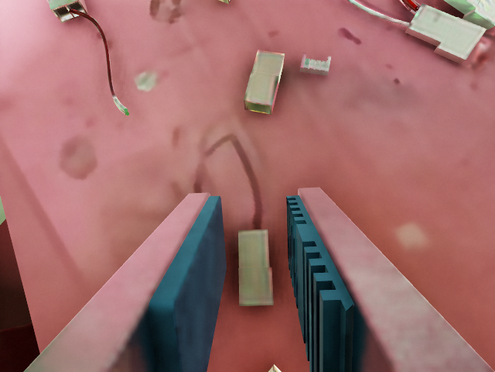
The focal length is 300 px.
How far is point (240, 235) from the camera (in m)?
0.10
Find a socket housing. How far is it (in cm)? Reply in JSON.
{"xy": [251, 276], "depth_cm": 9.6}
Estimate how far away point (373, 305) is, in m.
0.03
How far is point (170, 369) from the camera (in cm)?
3.6
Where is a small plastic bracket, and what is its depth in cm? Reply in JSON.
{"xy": [316, 64], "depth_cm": 12.0}
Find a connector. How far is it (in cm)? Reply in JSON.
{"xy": [76, 8], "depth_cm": 13.9}
